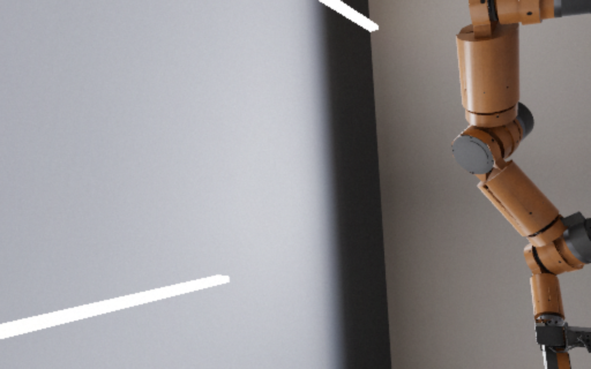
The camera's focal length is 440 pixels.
I'd like to know which is nearer the camera: the spot at (566, 9) or the spot at (518, 133).
the spot at (566, 9)
Where along the depth axis is the spot at (502, 37), counting from the camera?
around 766 millimeters
Depth reading at the spot at (469, 107)?
around 874 millimeters
Is the spot at (477, 28) in excess of 300 millimeters from the lens?
yes
What's the camera depth reading for the spot at (566, 343)?
around 715 millimeters
